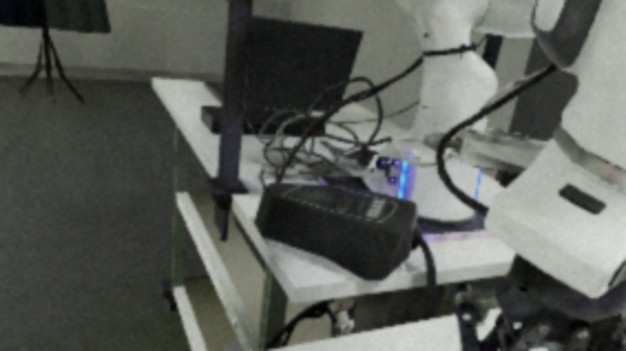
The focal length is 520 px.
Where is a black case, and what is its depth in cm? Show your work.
Location: (313, 215)
Endpoints: (268, 183), (435, 269)
Size in pixels = √((435 - 268)² + (269 - 183)²) = 188 px
True size ≈ 25.5 cm
Depth = focal length × true size / size in pixels = 520 × 25.5 / 188 = 70.5 cm
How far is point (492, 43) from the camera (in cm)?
113.8
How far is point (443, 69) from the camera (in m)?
0.752
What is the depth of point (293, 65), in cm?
137.4
